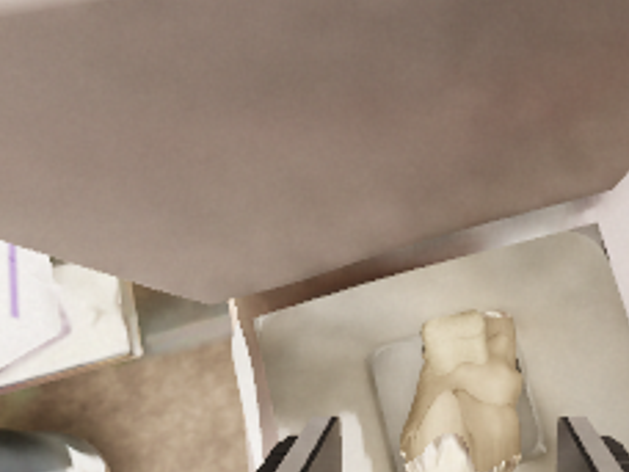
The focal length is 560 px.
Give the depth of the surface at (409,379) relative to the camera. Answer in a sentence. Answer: From the viewpoint of this photo, the surface at (409,379) is 58.5 cm away.
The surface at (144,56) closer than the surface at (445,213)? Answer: yes
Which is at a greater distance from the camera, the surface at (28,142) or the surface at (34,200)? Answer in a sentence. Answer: Of the pair the surface at (28,142) and the surface at (34,200), the one farther out is the surface at (34,200).
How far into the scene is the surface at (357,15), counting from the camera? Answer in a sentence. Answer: The surface at (357,15) is at a depth of 9.7 cm.
